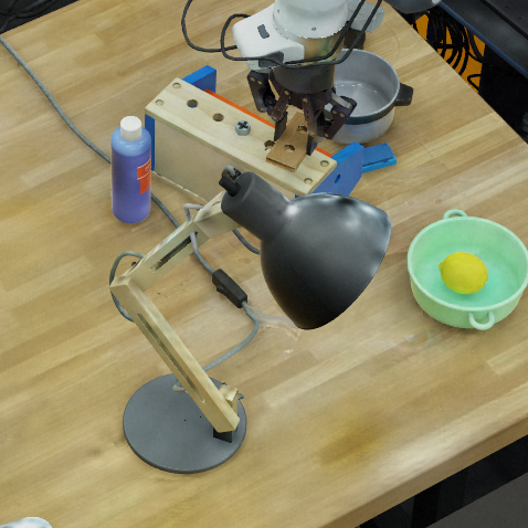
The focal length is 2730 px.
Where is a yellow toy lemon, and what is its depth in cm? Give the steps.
Position in the image: (470, 276)
Edges: (447, 256), (480, 289)
Span in pixels = √((480 - 447)² + (289 - 256)²) = 47 px
Actual span ≈ 5.8 cm
Distance = focal length × actual span / span in pixels = 2730 × 5.8 / 47 = 336.9 cm
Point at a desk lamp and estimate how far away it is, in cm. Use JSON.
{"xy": [306, 255], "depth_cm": 287.6}
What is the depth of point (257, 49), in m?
3.202
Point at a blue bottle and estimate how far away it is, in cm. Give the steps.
Position in the image: (125, 204)
Edges: (111, 175), (151, 175)
Span in pixels = 151 - 111 = 40 px
Actual span ≈ 5.0 cm
Distance = focal length × actual span / span in pixels = 2730 × 5.0 / 40 = 341.2 cm
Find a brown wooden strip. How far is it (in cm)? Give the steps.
Position in the image: (297, 143)
Edges: (281, 135), (306, 152)
Span in pixels = √((306 - 281)² + (152 - 135)²) = 30 px
Actual span ≈ 3.9 cm
Distance = focal length × actual span / span in pixels = 2730 × 3.9 / 30 = 354.9 cm
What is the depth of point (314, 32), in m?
3.182
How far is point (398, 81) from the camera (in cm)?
359.7
